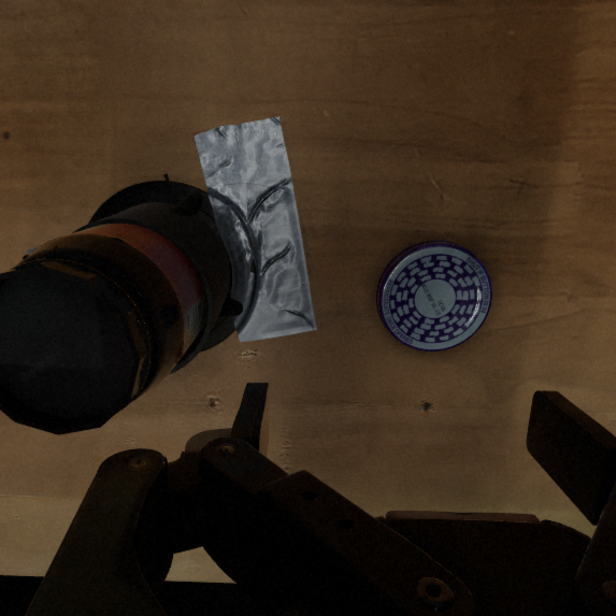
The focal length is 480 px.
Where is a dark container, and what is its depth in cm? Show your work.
Position in the image: (88, 341)
Opposite edges: (31, 252), (137, 398)
Span in pixels = √((137 − 31)² + (398 − 252)²) = 180 px
True span ≈ 6.3 cm
Distance from the camera = focal length × true span / span in pixels = 480 × 6.3 / 180 = 16.8 cm
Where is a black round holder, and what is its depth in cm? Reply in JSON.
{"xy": [204, 245], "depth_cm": 23.9}
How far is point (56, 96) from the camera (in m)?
0.262
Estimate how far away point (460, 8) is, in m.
0.242
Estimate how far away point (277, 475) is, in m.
0.099
